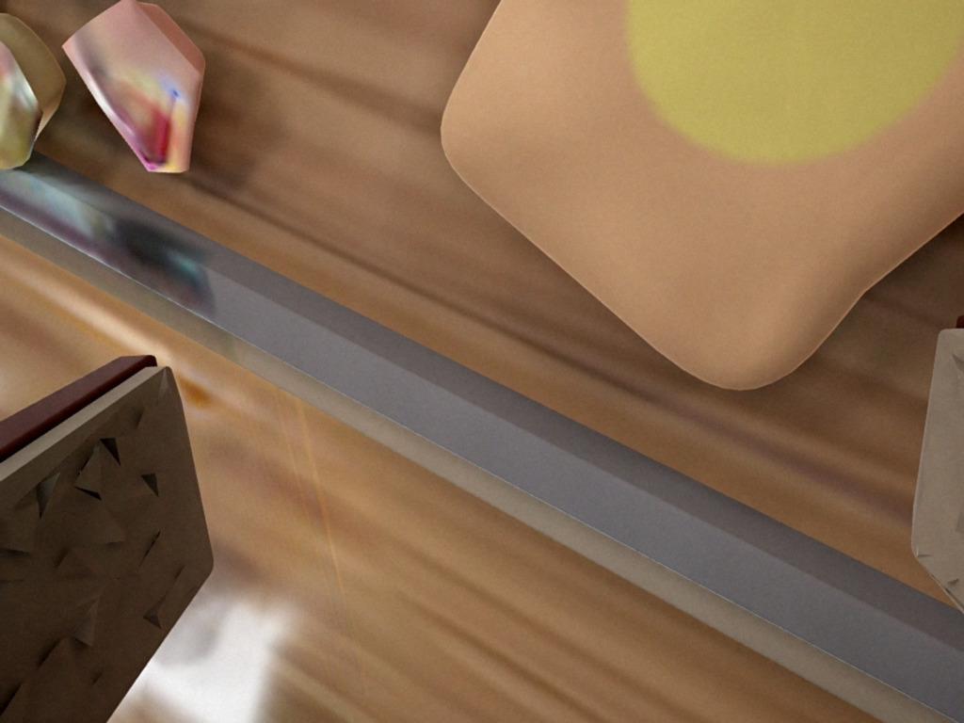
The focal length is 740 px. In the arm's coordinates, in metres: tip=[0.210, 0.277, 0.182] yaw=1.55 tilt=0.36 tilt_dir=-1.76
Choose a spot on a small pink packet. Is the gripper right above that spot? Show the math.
Small pink packet: pixel (136, 61)
Spot straight below the gripper: (732, 246)
Offset right in the picture ≈ -0.224 m
Offset up in the picture ≈ 0.074 m
Picture right, in the arm's axes = (cos(yaw), sin(yaw)) = (cos(1.55), sin(1.55)) = (0.021, 1.000)
Picture up, in the arm's axes = (-sin(yaw), cos(yaw)) = (-1.000, 0.021)
Move = offset right × picture right + offset up × picture up = -0.224 × (0.021, 1.000) + 0.074 × (-1.000, 0.021) = (-0.079, -0.222) m
Goal = tip + move = (0.210, 0.277) + (-0.079, -0.222) = (0.131, 0.055) m
Length of the move = √((-0.079)² + (-0.222)²) = 0.236 m
Lined up (within 0.02 m)? 0.236 ≥ 0.02, so no
